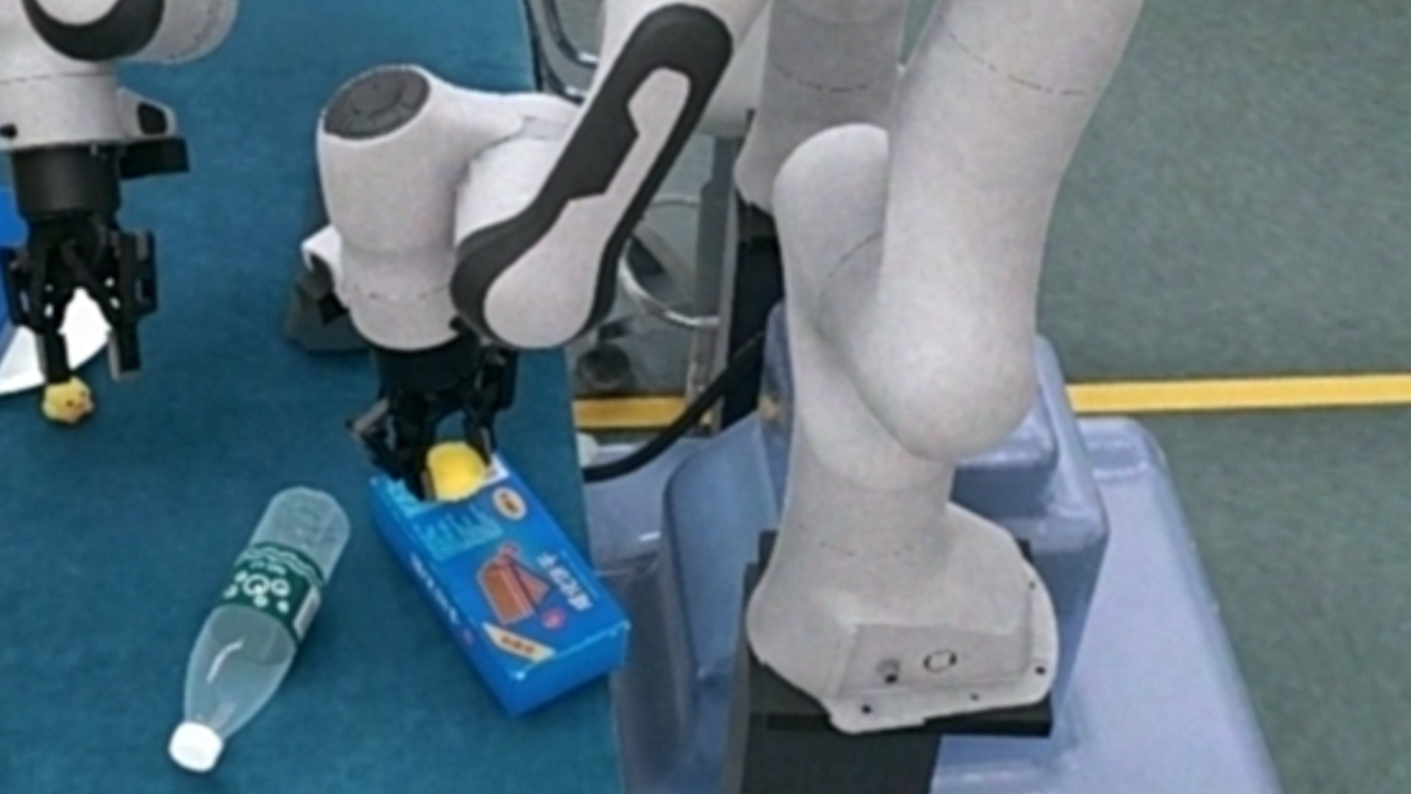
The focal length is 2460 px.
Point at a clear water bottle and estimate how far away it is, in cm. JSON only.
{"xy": [303, 551], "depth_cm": 173.2}
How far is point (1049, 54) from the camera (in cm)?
136.7
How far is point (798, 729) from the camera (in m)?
1.727
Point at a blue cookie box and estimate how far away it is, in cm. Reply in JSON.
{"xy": [518, 643], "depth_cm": 170.3}
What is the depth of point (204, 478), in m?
1.853
